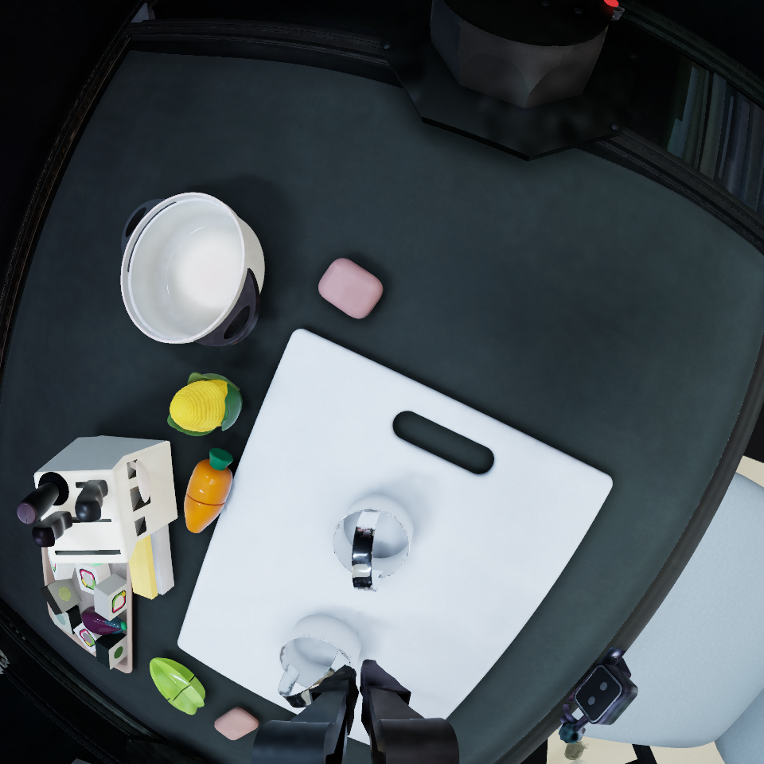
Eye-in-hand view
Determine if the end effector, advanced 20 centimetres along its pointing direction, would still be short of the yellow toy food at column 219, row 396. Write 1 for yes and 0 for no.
0
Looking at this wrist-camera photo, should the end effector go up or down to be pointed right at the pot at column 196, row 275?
up
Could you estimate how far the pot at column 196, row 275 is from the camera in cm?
33.9
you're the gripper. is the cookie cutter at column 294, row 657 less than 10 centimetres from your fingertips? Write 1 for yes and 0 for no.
0
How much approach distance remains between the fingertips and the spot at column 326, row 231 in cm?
13.4
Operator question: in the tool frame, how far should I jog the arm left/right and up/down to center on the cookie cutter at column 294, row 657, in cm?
left by 6.1, down by 10.1
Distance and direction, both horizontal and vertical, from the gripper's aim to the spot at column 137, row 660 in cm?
left by 27.5, down by 18.4
